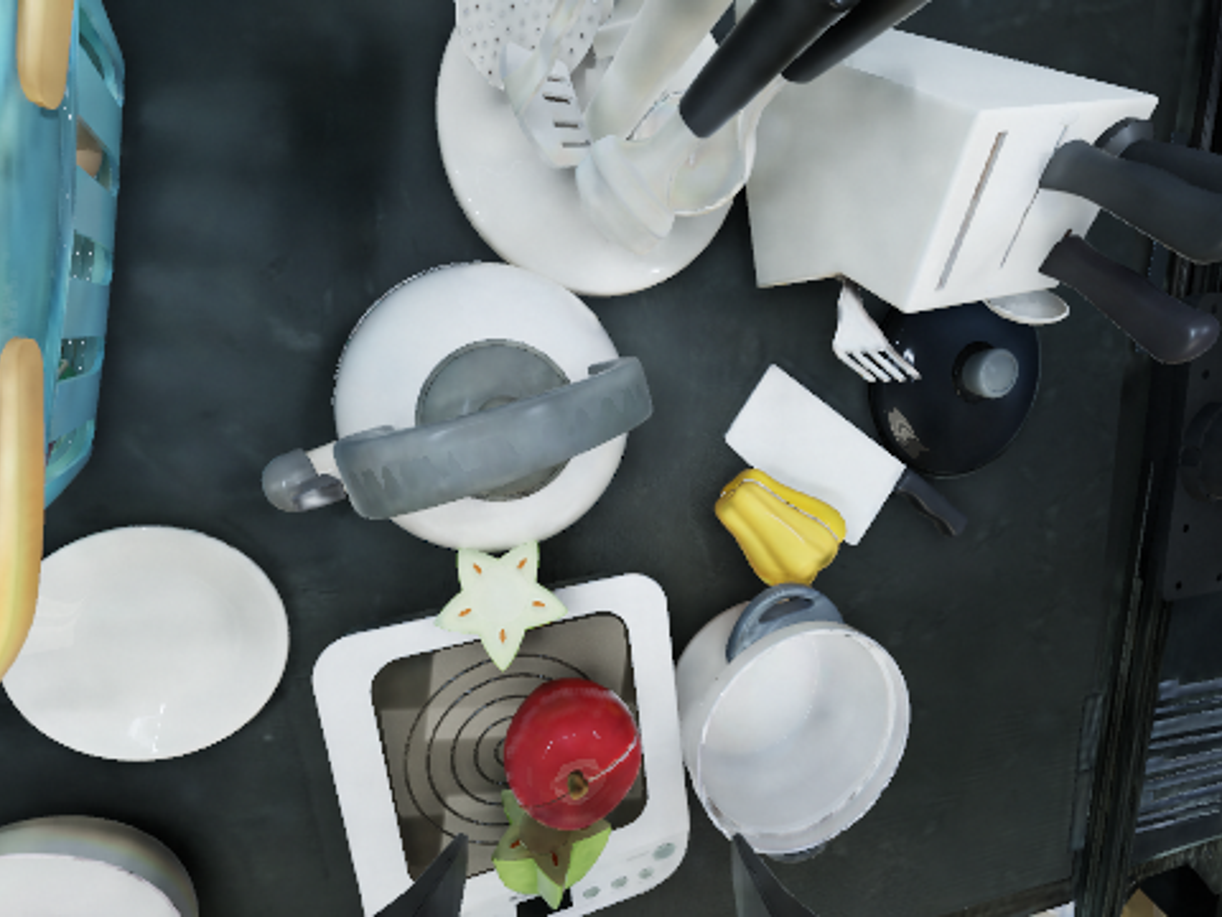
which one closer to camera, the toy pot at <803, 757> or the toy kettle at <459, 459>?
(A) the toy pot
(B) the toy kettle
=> (B)
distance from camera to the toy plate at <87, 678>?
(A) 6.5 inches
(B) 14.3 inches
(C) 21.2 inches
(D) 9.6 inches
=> (D)
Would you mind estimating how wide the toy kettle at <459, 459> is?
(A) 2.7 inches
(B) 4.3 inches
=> (B)
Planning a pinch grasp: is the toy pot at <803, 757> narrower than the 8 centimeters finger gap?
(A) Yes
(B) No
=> (B)
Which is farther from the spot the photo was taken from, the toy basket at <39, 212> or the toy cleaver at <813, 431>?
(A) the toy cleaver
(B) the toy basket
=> (A)
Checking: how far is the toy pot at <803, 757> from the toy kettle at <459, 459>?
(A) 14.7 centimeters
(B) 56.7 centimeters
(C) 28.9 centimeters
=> (C)
